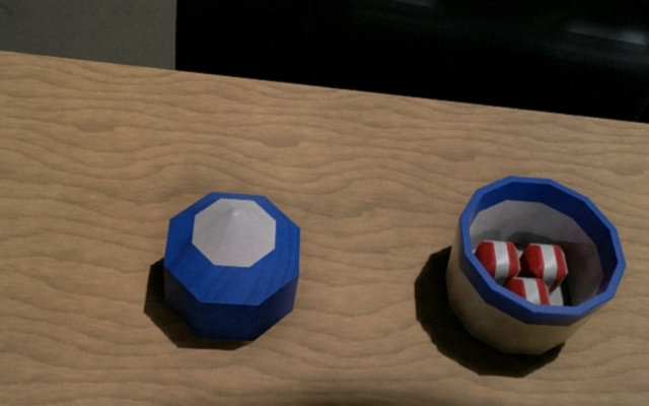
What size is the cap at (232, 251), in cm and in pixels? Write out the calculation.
Actual span ≈ 4.2 cm
Edges: (226, 339), (236, 194)
Span in the image = √((236 - 226)² + (339 - 194)²) = 145 px
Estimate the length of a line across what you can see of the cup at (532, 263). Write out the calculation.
Actual span ≈ 5.3 cm
Edges: (492, 346), (570, 188)
Span in the image = √((570 - 492)² + (346 - 188)²) = 176 px
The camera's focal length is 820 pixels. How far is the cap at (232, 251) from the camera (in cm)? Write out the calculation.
Distance from the camera = focal length × actual span / span in the image = 820 × 4.2 / 145 = 23.8 cm
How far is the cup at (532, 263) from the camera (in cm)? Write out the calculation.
Distance from the camera = focal length × actual span / span in the image = 820 × 5.3 / 176 = 24.7 cm
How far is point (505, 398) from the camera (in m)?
0.239
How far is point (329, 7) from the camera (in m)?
0.514
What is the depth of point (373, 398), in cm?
23.4
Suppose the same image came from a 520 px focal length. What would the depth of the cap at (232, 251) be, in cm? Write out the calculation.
Distance from the camera = focal length × actual span / span in the image = 520 × 4.2 / 145 = 15.1 cm
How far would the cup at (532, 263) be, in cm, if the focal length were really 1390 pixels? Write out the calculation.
Distance from the camera = focal length × actual span / span in the image = 1390 × 5.3 / 176 = 41.9 cm
